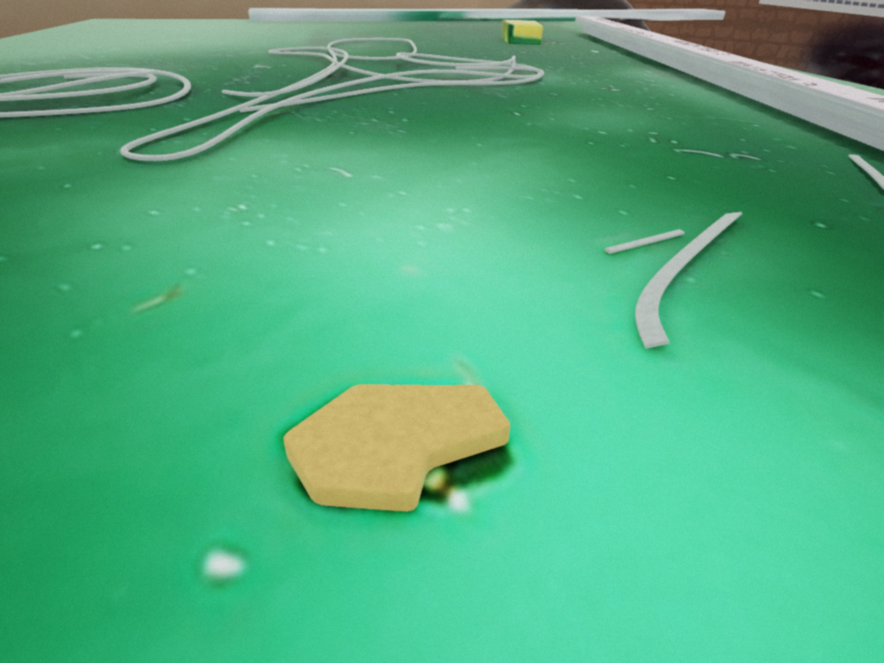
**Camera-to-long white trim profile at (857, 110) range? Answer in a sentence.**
The camera is separated from the long white trim profile at (857, 110) by 0.391 m.

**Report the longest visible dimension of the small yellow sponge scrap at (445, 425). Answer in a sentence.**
At its longest, the small yellow sponge scrap at (445, 425) measures roughly 0.054 m.

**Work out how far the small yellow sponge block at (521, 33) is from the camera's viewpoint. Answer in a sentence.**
Seen from the camera, the small yellow sponge block at (521, 33) lies at a depth of 0.921 m.

